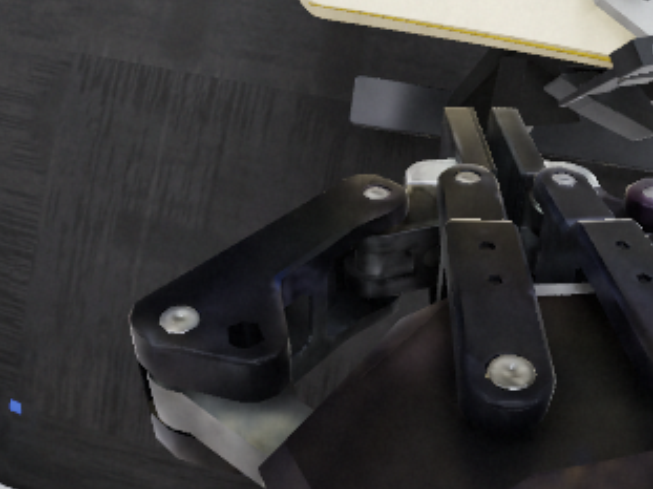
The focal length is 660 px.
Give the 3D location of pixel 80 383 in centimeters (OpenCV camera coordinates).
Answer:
(-41.1, 24.5, 105.6)

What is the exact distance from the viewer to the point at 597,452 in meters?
0.07

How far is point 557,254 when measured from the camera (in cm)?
11.4

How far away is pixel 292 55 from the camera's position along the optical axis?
3.357 feet

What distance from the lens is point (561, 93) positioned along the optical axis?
0.39 m

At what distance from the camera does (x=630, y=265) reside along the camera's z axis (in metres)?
0.09

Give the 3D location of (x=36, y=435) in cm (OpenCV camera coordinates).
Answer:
(-50.3, 35.2, 106.3)

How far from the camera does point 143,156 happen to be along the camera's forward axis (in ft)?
3.40

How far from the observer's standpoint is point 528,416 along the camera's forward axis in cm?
7.4

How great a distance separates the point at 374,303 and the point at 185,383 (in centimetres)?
5.0

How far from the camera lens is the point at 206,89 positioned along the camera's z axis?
1.03 metres

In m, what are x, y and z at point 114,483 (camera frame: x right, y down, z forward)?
(-0.363, 0.423, 1.061)

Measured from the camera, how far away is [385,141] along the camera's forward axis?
3.358 ft
